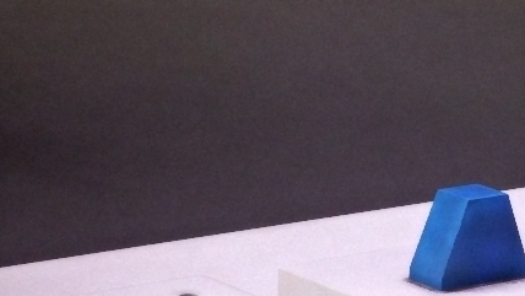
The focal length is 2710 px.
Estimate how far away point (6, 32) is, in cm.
80.3
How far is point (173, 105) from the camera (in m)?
0.716
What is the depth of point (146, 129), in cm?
68.6
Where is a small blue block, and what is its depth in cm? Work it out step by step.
Location: (471, 216)
Edges: (417, 244), (517, 226)
Size in the image = sqrt((517 - 417)^2 + (244 - 226)^2) = 102 px
Real size ≈ 1.9 cm
Distance from the camera = focal length * real size / size in the image = 2710 * 1.9 / 102 = 50.5 cm
